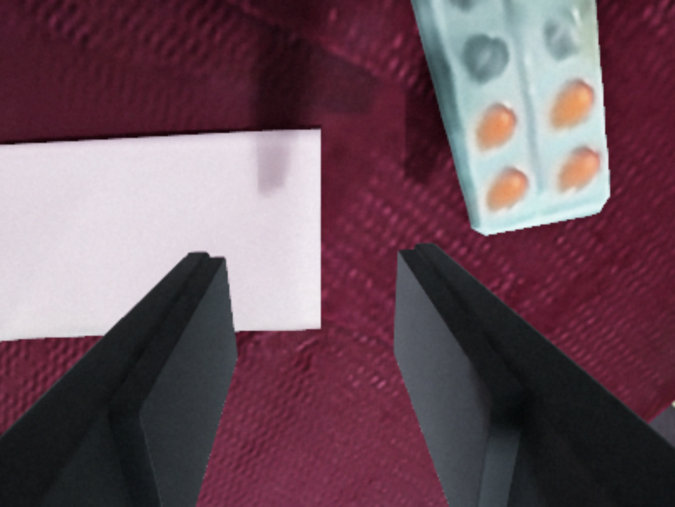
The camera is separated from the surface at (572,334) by 13.3 centimeters.
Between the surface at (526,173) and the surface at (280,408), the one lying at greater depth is the surface at (280,408).
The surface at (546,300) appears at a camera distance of 12.8 centimeters.
